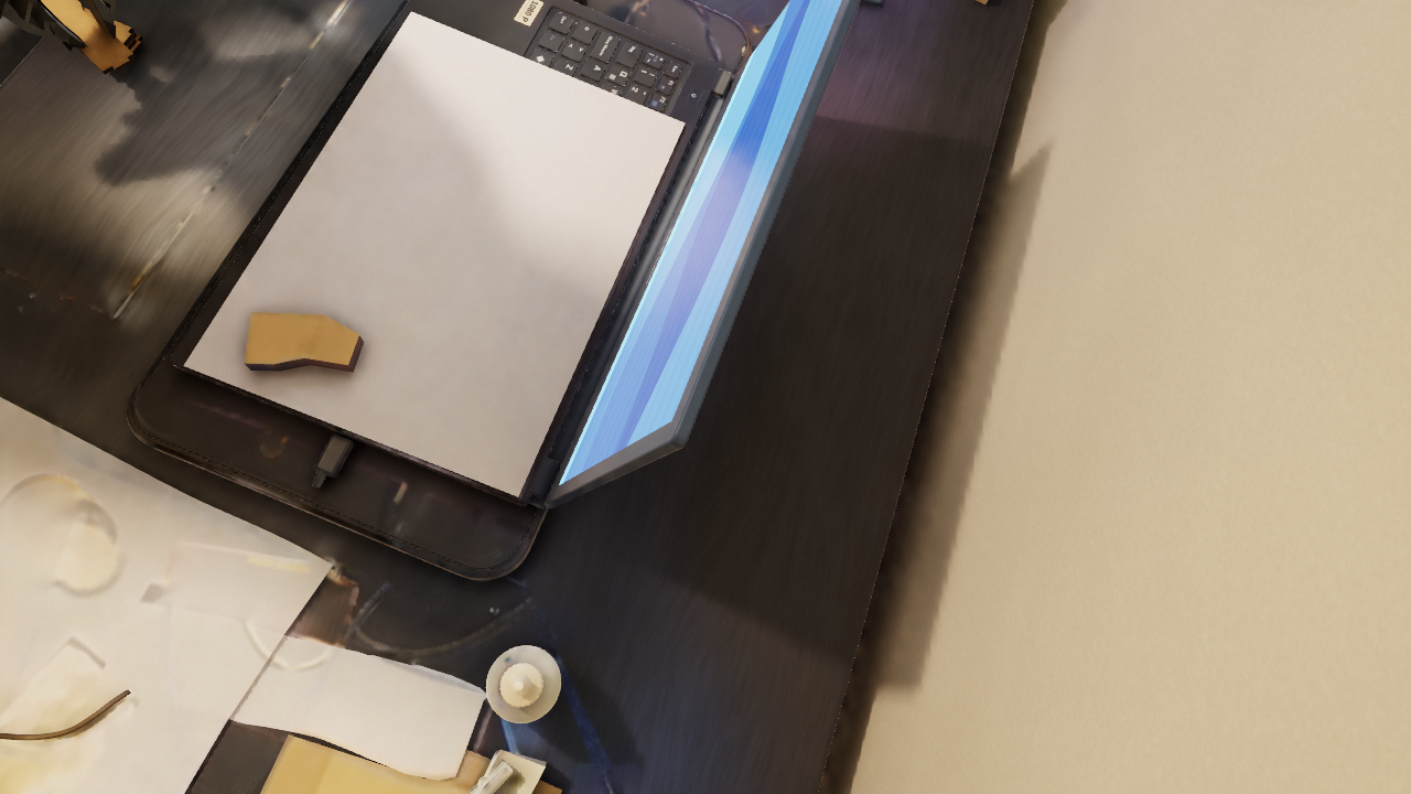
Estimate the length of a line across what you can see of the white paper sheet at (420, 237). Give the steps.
Actual span ≈ 21.2 cm
Opposite edges: (300, 184), (598, 317)
Apparent span = √((598 - 300)² + (317 - 184)²) = 326 px
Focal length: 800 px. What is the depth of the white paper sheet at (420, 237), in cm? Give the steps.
Depth = focal length · actual span / apparent span = 800 · 21.2 / 326 = 52.0 cm
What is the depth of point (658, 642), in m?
0.505
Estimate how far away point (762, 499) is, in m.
0.546
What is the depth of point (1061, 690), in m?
0.359
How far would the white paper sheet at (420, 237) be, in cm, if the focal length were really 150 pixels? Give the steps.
Depth = focal length · actual span / apparent span = 150 · 21.2 / 326 = 9.8 cm
